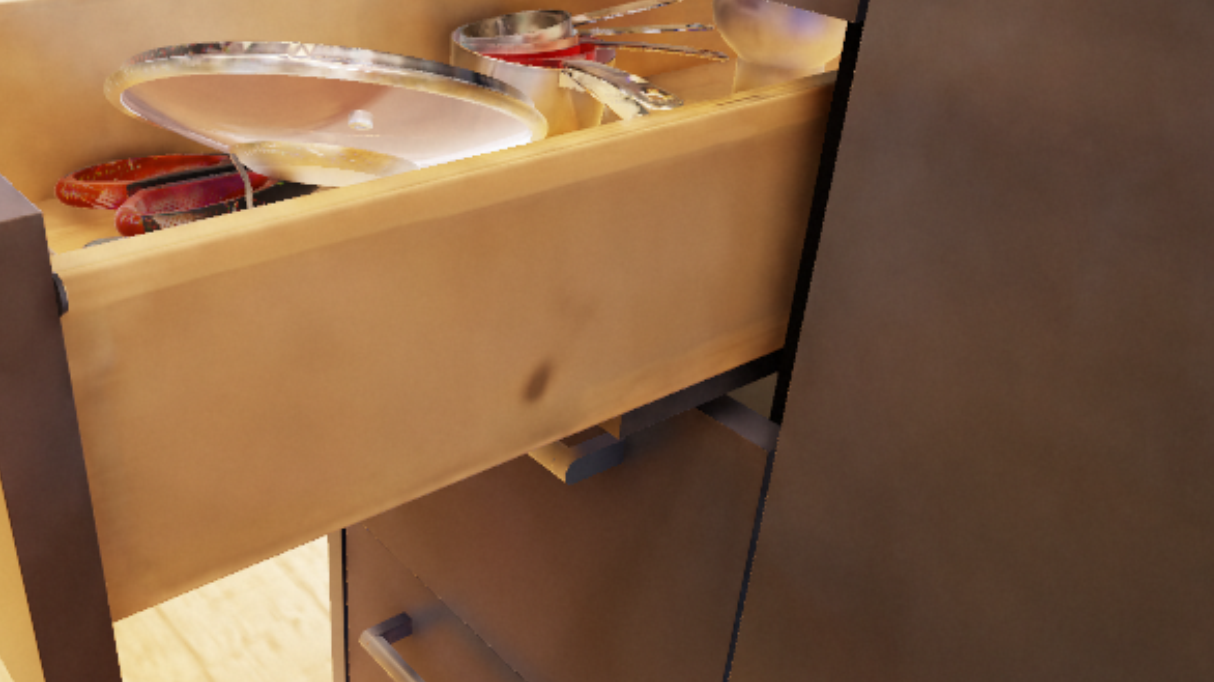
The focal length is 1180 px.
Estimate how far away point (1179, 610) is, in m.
0.329
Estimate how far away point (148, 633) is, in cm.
115.7
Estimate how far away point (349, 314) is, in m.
0.324
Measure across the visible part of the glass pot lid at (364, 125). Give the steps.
Physical size ≈ 15.5 cm
Edge pixels: (153, 125), (546, 125)
Apparent size = 546 − 153 = 393 px
